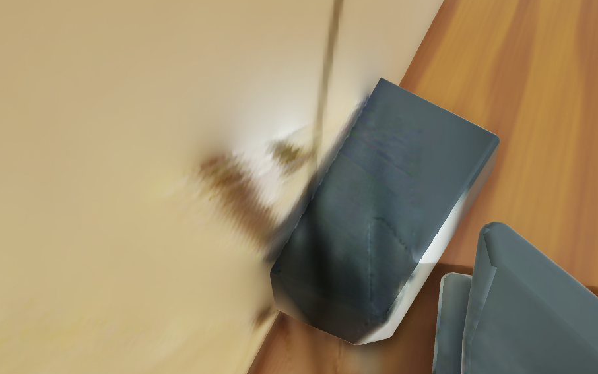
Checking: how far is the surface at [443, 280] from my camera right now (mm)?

Approx. 83 mm

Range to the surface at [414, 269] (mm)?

Approx. 103 mm

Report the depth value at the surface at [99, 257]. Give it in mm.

Approx. 63 mm

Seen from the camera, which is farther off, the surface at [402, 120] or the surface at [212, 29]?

The surface at [402, 120]

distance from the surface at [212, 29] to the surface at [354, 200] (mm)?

Approx. 74 mm

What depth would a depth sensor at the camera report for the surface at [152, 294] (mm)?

Approx. 76 mm

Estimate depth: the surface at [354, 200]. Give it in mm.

Approx. 123 mm

